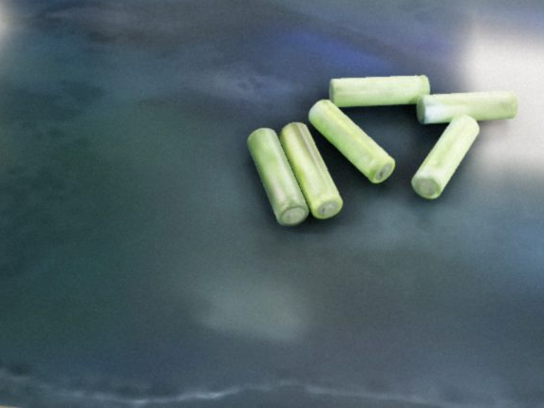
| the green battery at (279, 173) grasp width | 1.4 centimeters |
